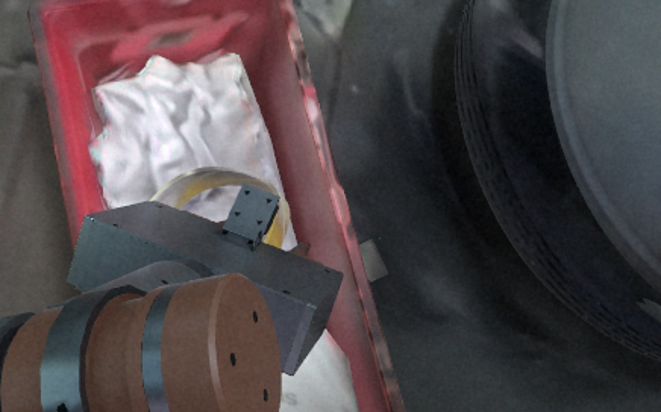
Q1. Quick one: point (x=197, y=114) or point (x=261, y=353), which is farther out from the camera?
A1. Point (x=197, y=114)

Q2. Quick one: point (x=660, y=252) or point (x=108, y=53), which is farther out from the camera?
A2. Point (x=108, y=53)

Q3. what depth is the black tyre at (x=573, y=261) at
(in centimetres)
A3. About 54.5 centimeters

Q4. Estimate the true distance between the black tyre at (x=573, y=261) and point (x=103, y=70). (in centimetres)
A4. About 45.2 centimeters

Q5. Tell me the distance from the camera to point (x=208, y=41). (in centimetres)
A5. About 60.0 centimeters

